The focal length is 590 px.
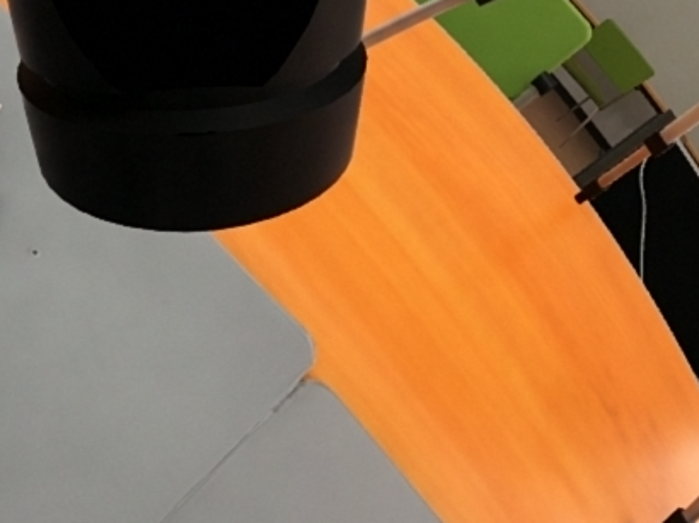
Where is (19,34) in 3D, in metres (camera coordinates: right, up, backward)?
(-0.010, 0.008, -0.016)

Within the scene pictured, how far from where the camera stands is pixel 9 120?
0.563 feet

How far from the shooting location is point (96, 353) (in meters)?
0.149

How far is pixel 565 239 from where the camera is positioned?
45.8 centimetres

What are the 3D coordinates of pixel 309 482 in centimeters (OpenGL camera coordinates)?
(-1.1, -6.8, -17.2)

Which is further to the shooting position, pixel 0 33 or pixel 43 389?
pixel 0 33

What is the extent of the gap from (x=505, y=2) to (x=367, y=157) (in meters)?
0.946

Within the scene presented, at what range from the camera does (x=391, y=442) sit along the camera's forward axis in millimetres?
208

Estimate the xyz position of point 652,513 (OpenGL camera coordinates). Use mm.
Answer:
(210, -155, -337)

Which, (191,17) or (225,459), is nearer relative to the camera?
(191,17)

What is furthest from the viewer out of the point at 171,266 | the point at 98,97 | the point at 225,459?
the point at 171,266

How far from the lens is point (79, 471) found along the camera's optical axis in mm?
127

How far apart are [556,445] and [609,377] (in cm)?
12.1

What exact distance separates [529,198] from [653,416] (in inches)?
7.65

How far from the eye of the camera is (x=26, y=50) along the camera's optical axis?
1.6 centimetres

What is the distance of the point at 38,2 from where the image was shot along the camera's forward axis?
0.57 inches

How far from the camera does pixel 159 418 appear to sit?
0.151 metres

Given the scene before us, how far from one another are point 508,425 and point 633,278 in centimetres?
36.6

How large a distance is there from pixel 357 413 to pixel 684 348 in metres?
1.670

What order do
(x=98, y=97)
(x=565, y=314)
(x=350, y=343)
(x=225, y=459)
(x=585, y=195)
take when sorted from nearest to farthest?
(x=98, y=97), (x=225, y=459), (x=350, y=343), (x=565, y=314), (x=585, y=195)

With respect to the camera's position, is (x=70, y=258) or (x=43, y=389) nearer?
(x=43, y=389)

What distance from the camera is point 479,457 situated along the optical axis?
0.238 m
